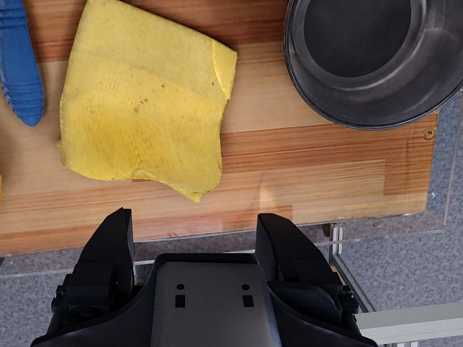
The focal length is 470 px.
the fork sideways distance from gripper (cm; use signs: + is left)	11
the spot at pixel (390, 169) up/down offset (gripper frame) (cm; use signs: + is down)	4
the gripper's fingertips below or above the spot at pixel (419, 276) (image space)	above
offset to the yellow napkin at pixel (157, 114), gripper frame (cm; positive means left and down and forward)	(2, -1, 13)
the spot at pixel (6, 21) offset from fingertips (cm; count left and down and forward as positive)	(11, -7, 13)
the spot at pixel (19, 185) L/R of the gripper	left
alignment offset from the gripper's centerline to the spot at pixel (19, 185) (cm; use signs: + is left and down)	(12, 4)
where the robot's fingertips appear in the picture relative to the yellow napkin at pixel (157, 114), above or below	below
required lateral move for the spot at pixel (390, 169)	right
